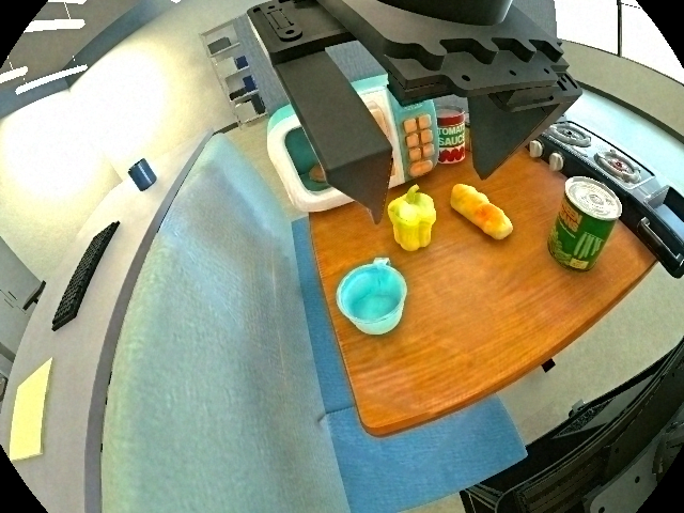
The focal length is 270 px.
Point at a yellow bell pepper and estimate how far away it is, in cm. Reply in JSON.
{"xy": [413, 231], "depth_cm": 27.7}
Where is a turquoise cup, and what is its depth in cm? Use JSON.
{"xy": [358, 300], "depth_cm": 26.4}
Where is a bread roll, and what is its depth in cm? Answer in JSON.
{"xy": [462, 195], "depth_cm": 30.3}
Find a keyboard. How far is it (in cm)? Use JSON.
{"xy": [98, 244], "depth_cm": 51.8}
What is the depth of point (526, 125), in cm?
9.7
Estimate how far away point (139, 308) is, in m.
0.164
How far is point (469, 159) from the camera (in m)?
0.399
